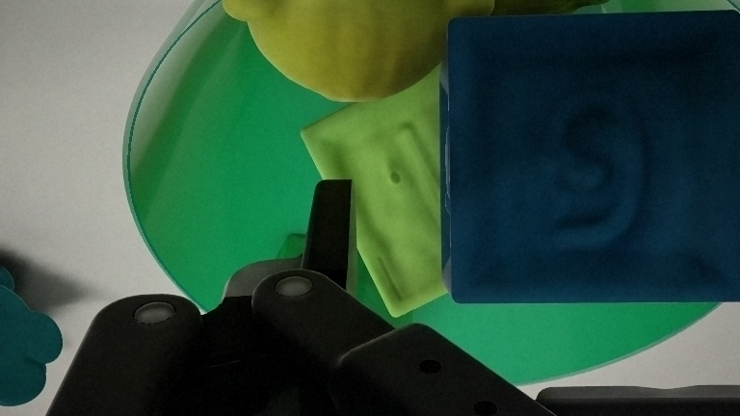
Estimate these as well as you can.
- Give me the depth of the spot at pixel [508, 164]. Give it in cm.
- I'd estimate 16 centimeters.
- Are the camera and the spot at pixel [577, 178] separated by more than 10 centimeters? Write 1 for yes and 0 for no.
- 1
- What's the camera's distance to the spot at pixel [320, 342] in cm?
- About 10 centimeters.
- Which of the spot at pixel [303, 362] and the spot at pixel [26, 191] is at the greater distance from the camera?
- the spot at pixel [26, 191]
